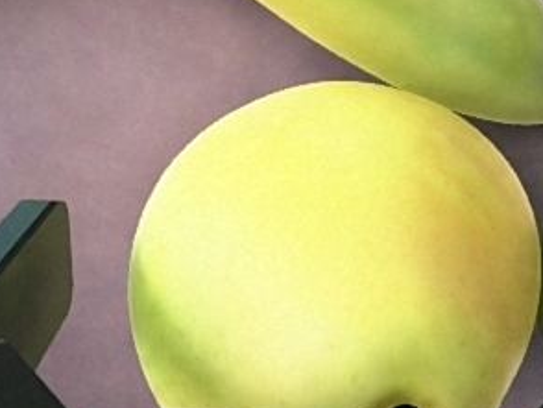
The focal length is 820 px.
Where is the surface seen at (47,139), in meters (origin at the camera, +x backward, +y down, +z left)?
(-0.192, -0.015, 0.051)

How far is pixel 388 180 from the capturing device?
0.408 feet

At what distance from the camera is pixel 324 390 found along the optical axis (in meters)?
0.114

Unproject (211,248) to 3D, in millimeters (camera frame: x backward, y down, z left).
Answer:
(-128, 7, 9)

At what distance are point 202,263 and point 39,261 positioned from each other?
0.027 metres

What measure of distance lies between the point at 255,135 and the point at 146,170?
0.063 m

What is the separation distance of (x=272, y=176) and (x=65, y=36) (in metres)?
0.080

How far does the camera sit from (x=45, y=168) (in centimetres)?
19.4

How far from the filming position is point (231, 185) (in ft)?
0.426

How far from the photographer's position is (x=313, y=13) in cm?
14.7

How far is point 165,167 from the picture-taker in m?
0.191

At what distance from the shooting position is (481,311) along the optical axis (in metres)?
0.120

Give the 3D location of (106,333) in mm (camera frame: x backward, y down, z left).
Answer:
(-205, 31, 39)

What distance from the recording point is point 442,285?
118mm

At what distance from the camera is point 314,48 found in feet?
0.590
